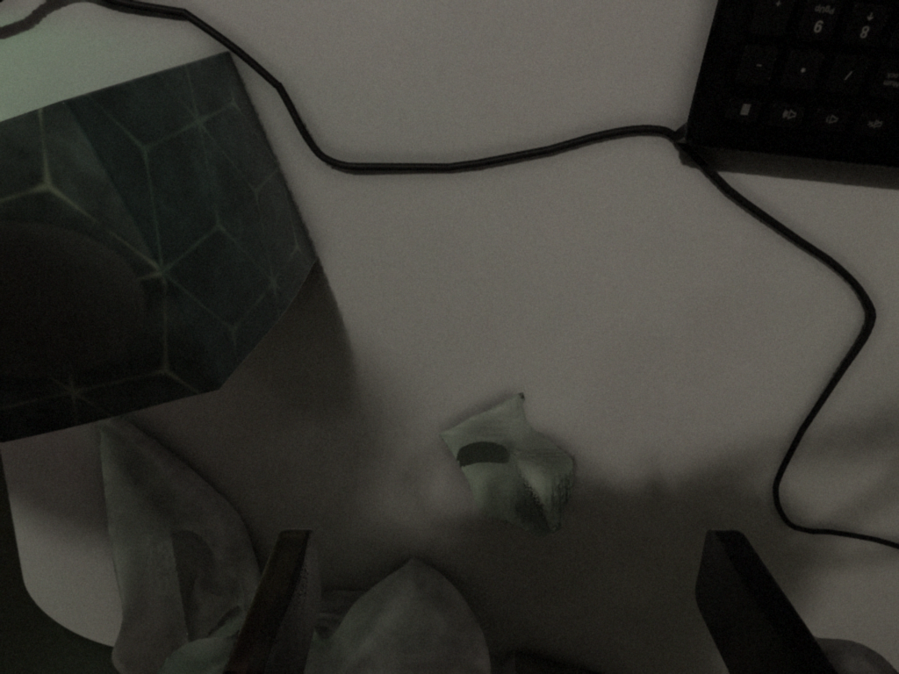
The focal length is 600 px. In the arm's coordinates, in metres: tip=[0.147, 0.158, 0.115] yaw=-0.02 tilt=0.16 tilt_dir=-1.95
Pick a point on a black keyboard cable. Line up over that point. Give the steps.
Black keyboard cable: at (415, 166)
Going straight down, the gripper lands at: (496, 222)
Error right in the picture ≈ -0.043 m
Error up in the picture ≈ 0.030 m
Picture right, in the arm's axes = (cos(yaw), sin(yaw)) = (cos(-0.02), sin(-0.02)) = (1.000, -0.020)
Picture up, in the arm's axes = (-sin(yaw), cos(yaw)) = (0.020, 1.000)
Move = error right × picture right + error up × picture up = -0.043 × (1.000, -0.020) + 0.030 × (0.020, 1.000) = (-0.042, 0.031) m
New position = tip + move = (0.147, 0.158) + (-0.042, 0.031) = (0.105, 0.189) m
Length of the move = √((-0.042)² + 0.031²) = 0.052 m
Already lined up (within 0.02 m)? 0.052 ≥ 0.02, so no
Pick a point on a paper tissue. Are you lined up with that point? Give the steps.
Paper tissue: at (506, 467)
Going straight down, the gripper lands at: (496, 222)
Error right in the picture ≈ 0.013 m
Error up in the picture ≈ -0.167 m
Picture right, in the arm's axes = (cos(yaw), sin(yaw)) = (cos(-0.02), sin(-0.02)) = (1.000, -0.020)
Picture up, in the arm's axes = (-sin(yaw), cos(yaw)) = (0.020, 1.000)
Move = error right × picture right + error up × picture up = 0.013 × (1.000, -0.020) + (-0.167) × (0.020, 1.000) = (0.010, -0.167) m
New position = tip + move = (0.147, 0.158) + (0.010, -0.167) = (0.157, -0.009) m
Length of the move = √(0.010² + (-0.167)²) = 0.167 m
Lined up (within 0.02 m)? 0.167 ≥ 0.02, so no
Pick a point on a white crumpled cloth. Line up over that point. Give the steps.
White crumpled cloth: at (167, 497)
Going straight down, the gripper lands at: (496, 222)
Error right in the picture ≈ -0.220 m
Error up in the picture ≈ -0.198 m
Picture right, in the arm's axes = (cos(yaw), sin(yaw)) = (cos(-0.02), sin(-0.02)) = (1.000, -0.020)
Picture up, in the arm's axes = (-sin(yaw), cos(yaw)) = (0.020, 1.000)
Move = error right × picture right + error up × picture up = -0.220 × (1.000, -0.020) + (-0.198) × (0.020, 1.000) = (-0.224, -0.194) m
New position = tip + move = (0.147, 0.158) + (-0.224, -0.194) = (-0.077, -0.036) m
Length of the move = √((-0.224)² + (-0.194)²) = 0.296 m
Already lined up (within 0.02 m)? 0.296 ≥ 0.02, so no
